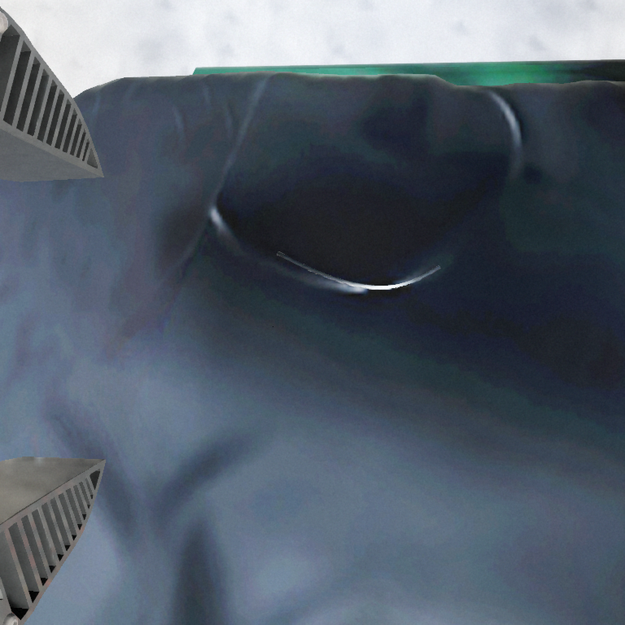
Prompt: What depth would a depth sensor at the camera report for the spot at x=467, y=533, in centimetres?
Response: 19.3 cm.

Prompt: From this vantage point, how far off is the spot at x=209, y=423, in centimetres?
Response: Close to 21.0 cm.

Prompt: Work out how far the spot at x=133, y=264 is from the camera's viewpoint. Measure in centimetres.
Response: Somewhere near 22.7 cm.

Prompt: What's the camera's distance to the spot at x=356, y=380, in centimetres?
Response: Its depth is about 19.8 cm.

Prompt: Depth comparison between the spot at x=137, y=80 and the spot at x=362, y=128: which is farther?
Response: The spot at x=137, y=80, I'd say.

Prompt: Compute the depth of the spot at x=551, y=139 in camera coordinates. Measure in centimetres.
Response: Estimated at 21.3 cm.

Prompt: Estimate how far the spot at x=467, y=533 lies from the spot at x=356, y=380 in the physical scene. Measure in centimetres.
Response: It's about 5.3 cm.

